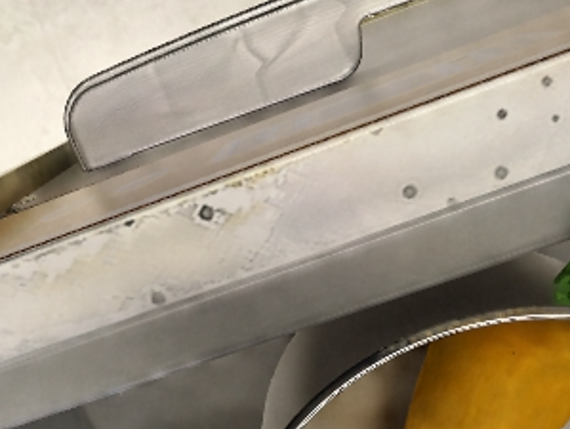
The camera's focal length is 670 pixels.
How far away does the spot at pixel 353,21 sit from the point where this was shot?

Close to 25.3 centimetres.

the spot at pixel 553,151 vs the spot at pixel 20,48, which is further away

It would be the spot at pixel 20,48.

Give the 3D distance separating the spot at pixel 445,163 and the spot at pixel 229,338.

Roughly 5.9 centimetres in a straight line.

